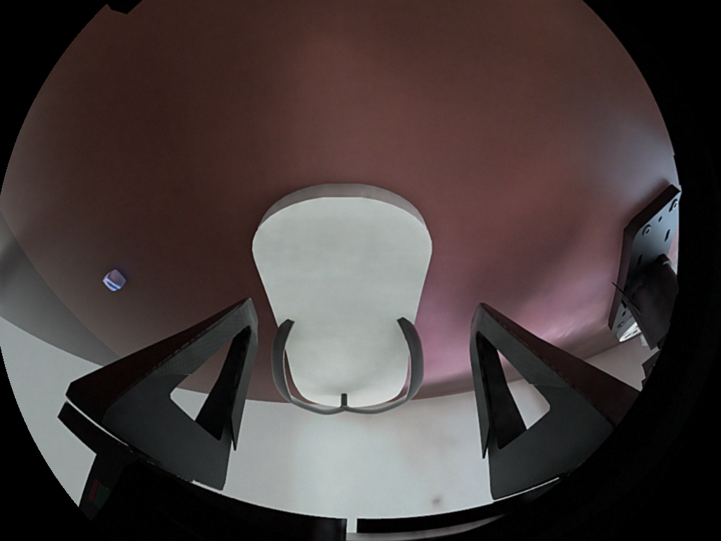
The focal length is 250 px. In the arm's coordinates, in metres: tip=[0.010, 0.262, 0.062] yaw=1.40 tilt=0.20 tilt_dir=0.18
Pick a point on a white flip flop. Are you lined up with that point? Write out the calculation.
White flip flop: pixel (311, 259)
Where the gripper would land: (360, 282)
Error right in the picture ≈ -0.020 m
Error up in the picture ≈ 0.015 m
Picture right, in the arm's axes = (cos(yaw), sin(yaw)) = (cos(1.40), sin(1.40)) = (0.170, 0.985)
Picture up, in the arm's axes = (-sin(yaw), cos(yaw)) = (-0.985, 0.170)
Move = error right * picture right + error up * picture up = -0.020 * (0.170, 0.985) + 0.015 * (-0.985, 0.170) = (-0.018, -0.017) m
Goal = tip + move = (0.010, 0.262) + (-0.018, -0.017) = (-0.008, 0.245) m
Distance to move = sqrt((-0.018)^2 + (-0.017)^2) = 0.025 m
Lined up (within 0.02 m)? 0.025 >= 0.02, so no
